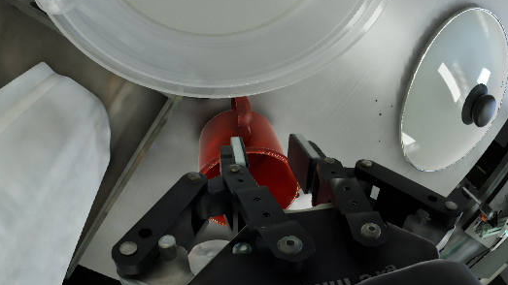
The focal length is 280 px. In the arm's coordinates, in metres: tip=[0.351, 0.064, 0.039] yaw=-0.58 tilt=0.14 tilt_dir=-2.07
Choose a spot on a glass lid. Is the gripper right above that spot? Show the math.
Glass lid: at (449, 86)
Going straight down, the gripper lands at: (243, 84)
Error right in the picture ≈ 0.248 m
Error up in the picture ≈ 0.003 m
Picture right, in the arm's axes = (cos(yaw), sin(yaw)) = (cos(-0.58), sin(-0.58)) = (0.836, -0.548)
Picture up, in the arm's axes = (-sin(yaw), cos(yaw)) = (0.548, 0.836)
Move = error right * picture right + error up * picture up = 0.248 * (0.836, -0.548) + 0.003 * (0.548, 0.836) = (0.209, -0.133) m
Goal = tip + move = (0.351, 0.064) + (0.209, -0.133) = (0.560, -0.069) m
Distance to move = sqrt(0.209^2 + (-0.133)^2) = 0.248 m
Lined up (within 0.02 m)? 0.248 >= 0.02, so no
